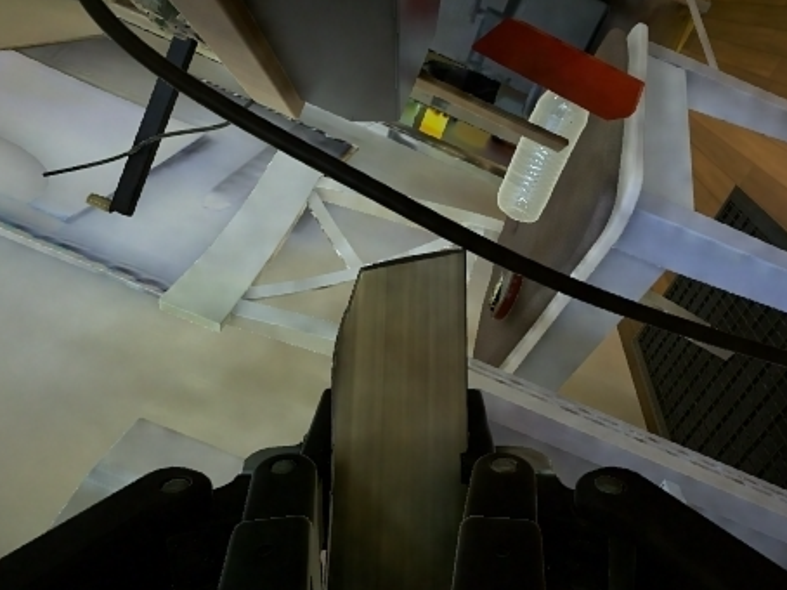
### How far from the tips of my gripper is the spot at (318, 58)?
0.164 meters

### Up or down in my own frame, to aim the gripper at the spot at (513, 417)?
down

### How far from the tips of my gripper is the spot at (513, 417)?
0.430 meters

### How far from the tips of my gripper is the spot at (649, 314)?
0.132 meters

